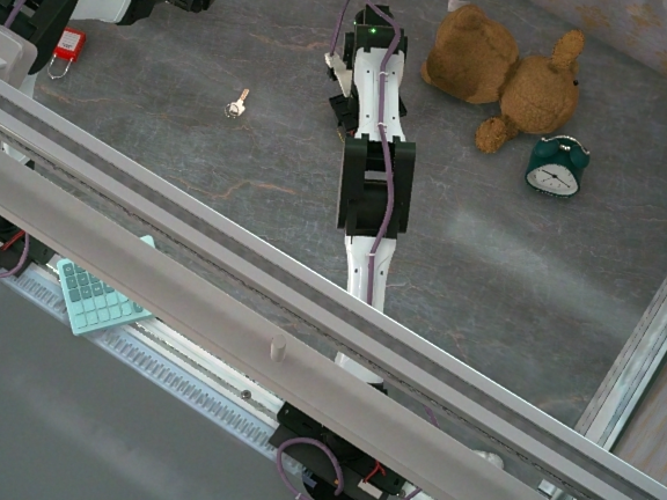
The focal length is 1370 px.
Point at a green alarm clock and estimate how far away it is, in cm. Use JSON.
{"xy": [555, 177], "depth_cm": 203.7}
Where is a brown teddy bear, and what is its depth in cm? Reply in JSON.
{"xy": [485, 60], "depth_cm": 204.0}
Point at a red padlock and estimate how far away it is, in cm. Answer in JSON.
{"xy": [68, 49], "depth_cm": 213.1}
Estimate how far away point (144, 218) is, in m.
0.947
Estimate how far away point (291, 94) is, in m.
2.133
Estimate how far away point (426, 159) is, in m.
2.094
